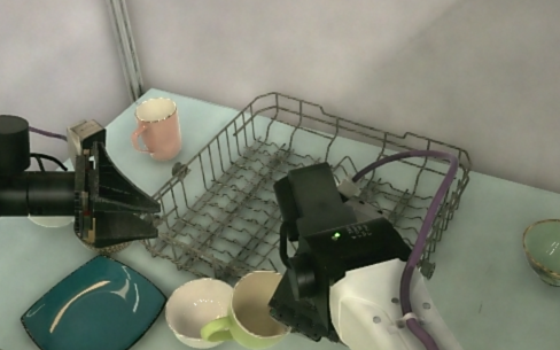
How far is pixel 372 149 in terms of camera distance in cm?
120.0

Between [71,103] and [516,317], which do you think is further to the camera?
[71,103]

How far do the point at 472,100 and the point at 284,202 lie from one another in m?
0.661

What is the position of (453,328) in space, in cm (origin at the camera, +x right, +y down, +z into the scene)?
(25.9, 23.0, 87.3)

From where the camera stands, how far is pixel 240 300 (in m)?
0.738

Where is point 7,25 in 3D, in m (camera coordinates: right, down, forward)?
(-0.499, -0.273, 1.045)

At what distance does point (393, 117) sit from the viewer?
3.807 ft

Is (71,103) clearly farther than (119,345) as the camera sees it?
Yes

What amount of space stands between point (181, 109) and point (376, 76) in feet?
1.538

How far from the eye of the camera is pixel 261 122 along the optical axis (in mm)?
1289

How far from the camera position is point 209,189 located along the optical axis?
1105mm

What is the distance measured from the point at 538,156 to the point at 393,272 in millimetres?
789

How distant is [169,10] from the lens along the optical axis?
1.240 metres

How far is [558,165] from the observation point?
42.12 inches

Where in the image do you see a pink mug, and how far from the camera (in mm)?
(160, 126), 1123 mm

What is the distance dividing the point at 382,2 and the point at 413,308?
30.03 inches

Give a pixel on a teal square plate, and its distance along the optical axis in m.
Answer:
[110,288], 0.939 m

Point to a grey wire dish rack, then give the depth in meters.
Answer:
[183,172], 1.038 meters

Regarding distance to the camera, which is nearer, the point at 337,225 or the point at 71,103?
the point at 337,225

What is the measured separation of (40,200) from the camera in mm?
685
